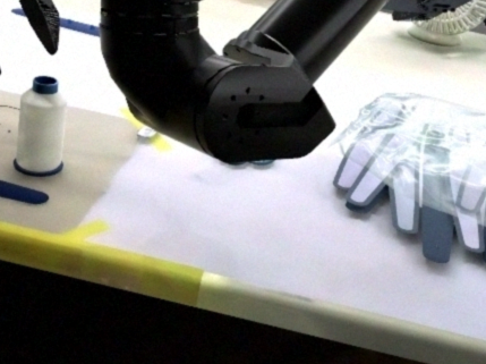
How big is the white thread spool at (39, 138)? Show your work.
Real size ≈ 11.8 cm
Edge pixels: (37, 176), (43, 76)
Apparent size = √((43 − 37)² + (176 − 76)²) = 100 px
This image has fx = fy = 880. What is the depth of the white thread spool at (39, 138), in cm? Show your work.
Depth = focal length × real size / apparent size = 880 × 11.8 / 100 = 103.8 cm
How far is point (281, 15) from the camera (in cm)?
75.4
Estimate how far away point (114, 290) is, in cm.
175.1
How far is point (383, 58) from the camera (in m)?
1.70
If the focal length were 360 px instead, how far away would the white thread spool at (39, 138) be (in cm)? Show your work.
Depth = focal length × real size / apparent size = 360 × 11.8 / 100 = 42.5 cm
